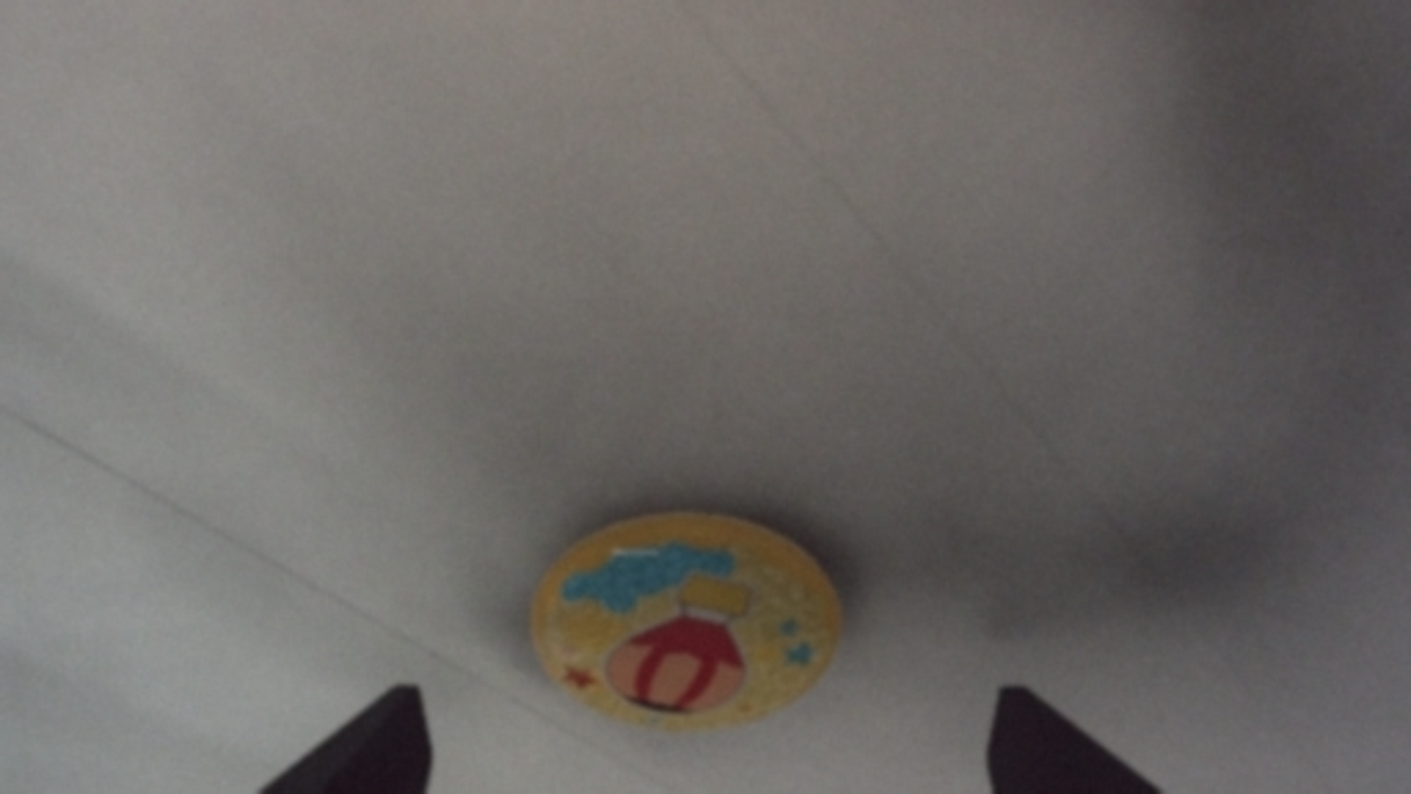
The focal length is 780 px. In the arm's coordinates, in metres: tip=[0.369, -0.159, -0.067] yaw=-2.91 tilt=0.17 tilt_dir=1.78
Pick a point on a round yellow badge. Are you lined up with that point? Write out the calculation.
Round yellow badge: pixel (640, 616)
Where the gripper would land: (709, 663)
Offset right in the picture ≈ -0.009 m
Offset up in the picture ≈ 0.010 m
Picture right, in the arm's axes = (cos(yaw), sin(yaw)) = (cos(-2.91), sin(-2.91)) = (-0.973, -0.230)
Picture up, in the arm's axes = (-sin(yaw), cos(yaw)) = (0.230, -0.973)
Move = offset right × picture right + offset up × picture up = -0.009 × (-0.973, -0.230) + 0.010 × (0.230, -0.973) = (0.011, -0.008) m
Goal = tip + move = (0.369, -0.159) + (0.011, -0.008) = (0.380, -0.167) m
Distance to move = √(0.011² + (-0.008)²) = 0.014 m
Lined up (within 0.02 m)? 0.014 < 0.02, so yes
